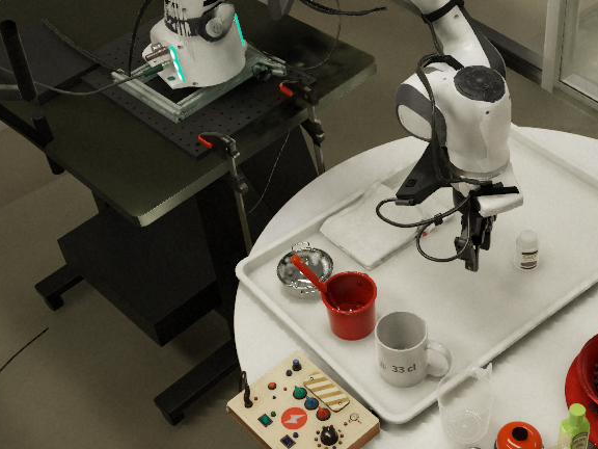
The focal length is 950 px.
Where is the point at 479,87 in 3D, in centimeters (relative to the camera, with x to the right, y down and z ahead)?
(24.2, -18.3, 128.0)

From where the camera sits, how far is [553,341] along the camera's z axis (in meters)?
1.537

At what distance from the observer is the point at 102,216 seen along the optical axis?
8.413ft

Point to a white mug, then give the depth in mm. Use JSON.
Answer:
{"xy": [404, 359], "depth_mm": 1446}

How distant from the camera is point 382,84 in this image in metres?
3.331

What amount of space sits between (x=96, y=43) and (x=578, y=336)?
119.6 cm

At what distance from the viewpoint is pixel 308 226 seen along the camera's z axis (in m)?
1.755

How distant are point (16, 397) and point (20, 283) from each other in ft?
1.400

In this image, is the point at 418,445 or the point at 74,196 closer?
the point at 418,445

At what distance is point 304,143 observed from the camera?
9.843 feet

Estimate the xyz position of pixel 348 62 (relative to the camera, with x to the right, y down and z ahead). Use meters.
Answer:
(0.099, -0.325, 1.914)

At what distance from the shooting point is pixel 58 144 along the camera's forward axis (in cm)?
183.2

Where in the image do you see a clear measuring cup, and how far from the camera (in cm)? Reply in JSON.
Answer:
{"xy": [456, 402], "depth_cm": 145.5}

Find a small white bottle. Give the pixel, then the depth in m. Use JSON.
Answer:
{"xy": [524, 249], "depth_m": 1.612}

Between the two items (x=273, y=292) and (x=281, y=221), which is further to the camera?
(x=281, y=221)

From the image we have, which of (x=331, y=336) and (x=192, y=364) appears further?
(x=192, y=364)

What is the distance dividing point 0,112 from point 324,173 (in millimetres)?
627

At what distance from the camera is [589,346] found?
1.446 m

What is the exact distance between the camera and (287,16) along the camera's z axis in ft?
6.789

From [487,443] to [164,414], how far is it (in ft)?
3.778
